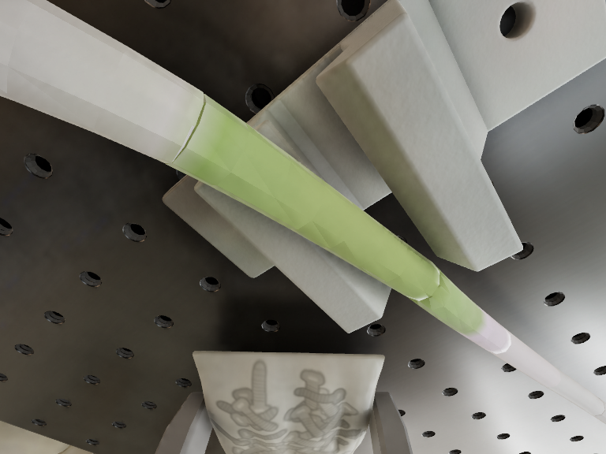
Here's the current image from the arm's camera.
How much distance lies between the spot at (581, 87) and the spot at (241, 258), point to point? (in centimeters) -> 8.6
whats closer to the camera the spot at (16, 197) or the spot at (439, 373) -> spot at (16, 197)
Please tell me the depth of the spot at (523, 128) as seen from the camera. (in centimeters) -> 6.4
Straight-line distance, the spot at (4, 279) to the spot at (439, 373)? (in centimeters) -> 14.9
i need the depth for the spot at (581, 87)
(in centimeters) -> 5.9
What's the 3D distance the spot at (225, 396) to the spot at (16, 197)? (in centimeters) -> 7.8
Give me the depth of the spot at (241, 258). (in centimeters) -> 8.0
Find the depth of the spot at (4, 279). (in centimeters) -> 9.8
